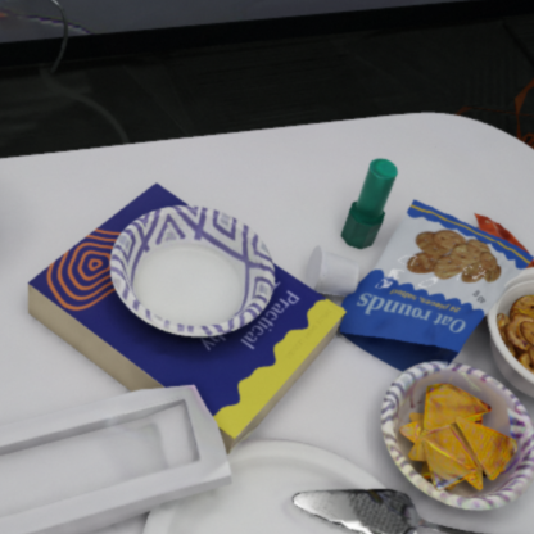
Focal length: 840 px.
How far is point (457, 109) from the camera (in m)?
2.24
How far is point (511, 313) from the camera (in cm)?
87.0
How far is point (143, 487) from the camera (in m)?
0.68
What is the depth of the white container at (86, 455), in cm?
70.5
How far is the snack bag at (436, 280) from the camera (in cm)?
90.7
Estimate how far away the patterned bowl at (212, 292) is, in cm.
77.3
